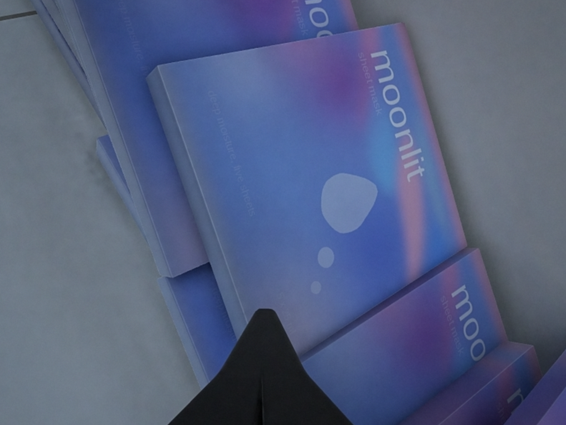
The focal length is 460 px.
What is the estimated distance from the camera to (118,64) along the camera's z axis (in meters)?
0.20

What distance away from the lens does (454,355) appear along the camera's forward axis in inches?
10.24

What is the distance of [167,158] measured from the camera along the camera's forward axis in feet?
0.68

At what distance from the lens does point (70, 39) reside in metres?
0.27

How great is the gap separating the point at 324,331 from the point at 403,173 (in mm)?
100

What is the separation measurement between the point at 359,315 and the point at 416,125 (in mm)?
115

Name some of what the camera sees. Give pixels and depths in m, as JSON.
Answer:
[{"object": "blue purple box", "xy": [344, 196], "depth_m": 0.236}]

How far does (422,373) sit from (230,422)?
20.7cm

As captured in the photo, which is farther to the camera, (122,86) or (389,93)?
(389,93)

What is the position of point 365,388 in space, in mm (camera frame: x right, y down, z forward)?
(40, 86, 227)

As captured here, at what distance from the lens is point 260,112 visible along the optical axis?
21.2 centimetres

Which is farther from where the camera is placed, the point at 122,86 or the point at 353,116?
the point at 353,116

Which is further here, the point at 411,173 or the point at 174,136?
the point at 411,173

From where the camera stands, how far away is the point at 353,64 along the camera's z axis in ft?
0.80

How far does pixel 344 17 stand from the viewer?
267 mm

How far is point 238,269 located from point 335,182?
0.224 feet

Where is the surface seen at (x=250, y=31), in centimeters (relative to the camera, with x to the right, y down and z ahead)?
(-1.7, -9.3, 23.3)

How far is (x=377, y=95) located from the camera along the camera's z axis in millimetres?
252
